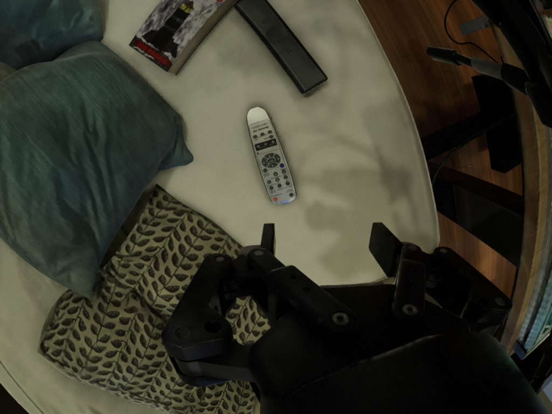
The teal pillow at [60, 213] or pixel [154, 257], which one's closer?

teal pillow at [60, 213]

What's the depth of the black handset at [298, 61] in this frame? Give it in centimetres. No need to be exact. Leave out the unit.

32

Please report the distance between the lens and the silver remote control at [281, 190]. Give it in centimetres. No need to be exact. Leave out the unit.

40

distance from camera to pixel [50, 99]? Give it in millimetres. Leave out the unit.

213

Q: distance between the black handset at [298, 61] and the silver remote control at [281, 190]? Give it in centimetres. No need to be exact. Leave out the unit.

21

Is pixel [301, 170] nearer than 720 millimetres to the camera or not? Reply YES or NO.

YES

